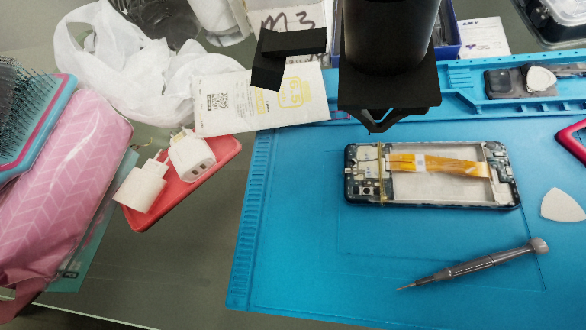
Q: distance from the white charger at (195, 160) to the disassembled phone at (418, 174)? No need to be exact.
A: Looks like 0.26 m.
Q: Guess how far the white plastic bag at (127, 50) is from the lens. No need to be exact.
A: Around 0.40 m.
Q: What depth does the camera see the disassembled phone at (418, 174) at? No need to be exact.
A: About 0.29 m from the camera.
